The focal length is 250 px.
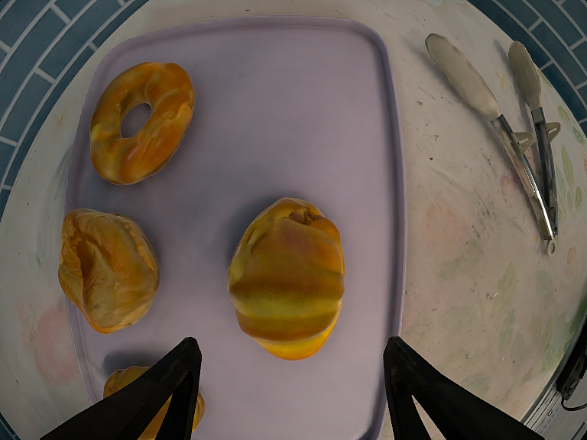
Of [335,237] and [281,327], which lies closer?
[281,327]

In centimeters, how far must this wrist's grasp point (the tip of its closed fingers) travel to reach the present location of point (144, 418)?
6.3

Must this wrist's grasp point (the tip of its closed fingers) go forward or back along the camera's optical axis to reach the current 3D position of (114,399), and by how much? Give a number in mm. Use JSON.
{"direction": "back", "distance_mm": 48}

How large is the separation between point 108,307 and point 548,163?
39.2 centimetres

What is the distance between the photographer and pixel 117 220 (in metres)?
0.130

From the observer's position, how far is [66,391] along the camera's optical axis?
0.155 m

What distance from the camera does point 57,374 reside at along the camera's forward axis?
156mm

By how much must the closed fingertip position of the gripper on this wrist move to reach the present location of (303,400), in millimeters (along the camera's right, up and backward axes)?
(8, -82, -63)

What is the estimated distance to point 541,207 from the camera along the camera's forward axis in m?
0.154

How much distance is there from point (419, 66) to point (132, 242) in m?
0.263

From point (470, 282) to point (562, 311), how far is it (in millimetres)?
189

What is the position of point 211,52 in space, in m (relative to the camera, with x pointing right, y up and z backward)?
(-0.070, 0.142, -0.173)

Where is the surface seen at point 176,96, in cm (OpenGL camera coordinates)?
(-8.2, 8.7, -14.9)

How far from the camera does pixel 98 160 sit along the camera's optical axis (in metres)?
0.150

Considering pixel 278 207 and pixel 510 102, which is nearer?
pixel 278 207

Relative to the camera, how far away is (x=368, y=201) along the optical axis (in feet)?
0.544

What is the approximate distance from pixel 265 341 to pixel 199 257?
7.3 centimetres

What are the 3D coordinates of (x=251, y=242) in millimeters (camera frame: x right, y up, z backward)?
(-23, -12, -133)

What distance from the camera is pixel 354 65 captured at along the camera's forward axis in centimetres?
17.3

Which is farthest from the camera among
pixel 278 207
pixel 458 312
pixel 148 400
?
pixel 458 312

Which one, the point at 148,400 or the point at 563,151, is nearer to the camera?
the point at 148,400

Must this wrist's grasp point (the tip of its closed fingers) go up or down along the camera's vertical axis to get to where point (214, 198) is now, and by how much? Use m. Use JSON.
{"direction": "up", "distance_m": 0.068}

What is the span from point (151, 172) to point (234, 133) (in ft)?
0.214

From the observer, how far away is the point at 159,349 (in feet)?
0.518

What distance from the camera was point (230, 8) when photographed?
0.593ft

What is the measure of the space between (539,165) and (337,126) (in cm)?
23.3

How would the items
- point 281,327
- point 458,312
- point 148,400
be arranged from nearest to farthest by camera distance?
point 148,400 → point 281,327 → point 458,312
